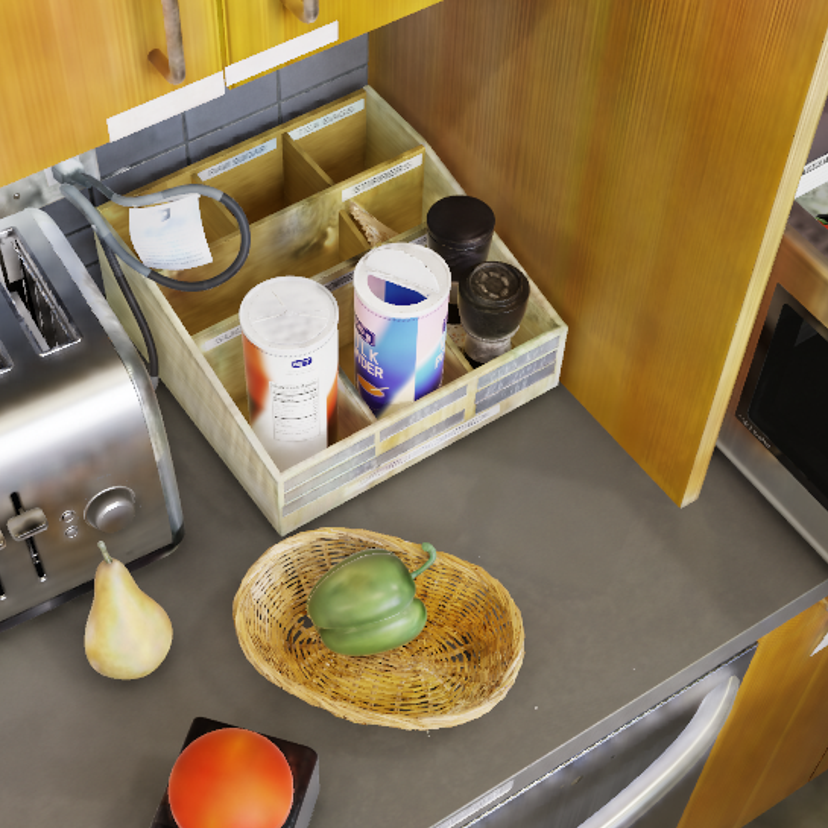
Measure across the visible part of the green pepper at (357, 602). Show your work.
Actual size ~ 8.3 cm
Edges: (307, 608), (414, 596)
Size in the image = sqrt((414 - 307)**2 + (608 - 596)**2) = 108 px
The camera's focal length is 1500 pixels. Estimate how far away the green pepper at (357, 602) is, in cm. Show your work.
Depth = focal length * actual size / size in the image = 1500 * 8.3 / 108 = 115.3 cm
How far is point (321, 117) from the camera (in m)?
1.398
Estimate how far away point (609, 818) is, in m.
1.199
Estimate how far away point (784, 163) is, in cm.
96.6
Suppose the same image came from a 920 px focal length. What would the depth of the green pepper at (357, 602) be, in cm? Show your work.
Depth = focal length * actual size / size in the image = 920 * 8.3 / 108 = 70.7 cm
